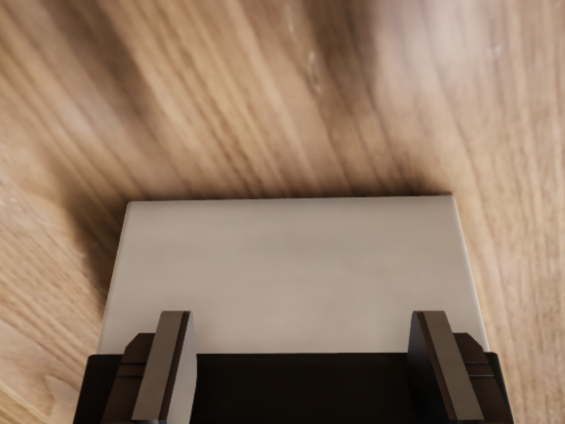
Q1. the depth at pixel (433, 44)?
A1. Approximately 18.9 centimetres.

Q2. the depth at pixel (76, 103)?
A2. Approximately 20.3 centimetres.

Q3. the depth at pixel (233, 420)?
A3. Approximately 17.5 centimetres.

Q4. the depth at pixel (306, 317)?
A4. Approximately 19.8 centimetres.

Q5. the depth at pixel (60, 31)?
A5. Approximately 18.6 centimetres.

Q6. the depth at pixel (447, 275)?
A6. Approximately 20.7 centimetres.

